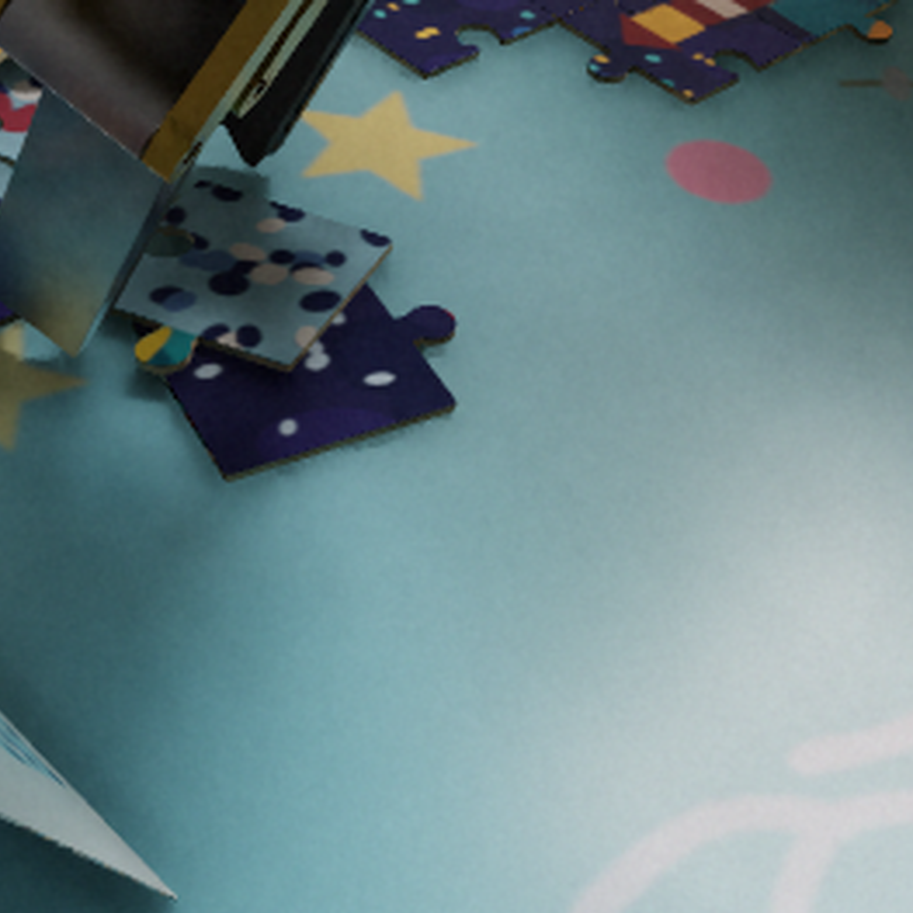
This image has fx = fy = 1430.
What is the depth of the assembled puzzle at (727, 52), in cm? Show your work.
True span ≈ 5.3 cm
Opposite edges: (601, 52), (801, 52)
Span in pixels = 801 - 601 = 200 px
Distance from the camera = focal length × true span / span in pixels = 1430 × 5.3 / 200 = 37.9 cm
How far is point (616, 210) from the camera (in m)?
0.31
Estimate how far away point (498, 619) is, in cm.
23.4
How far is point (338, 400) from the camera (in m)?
0.26
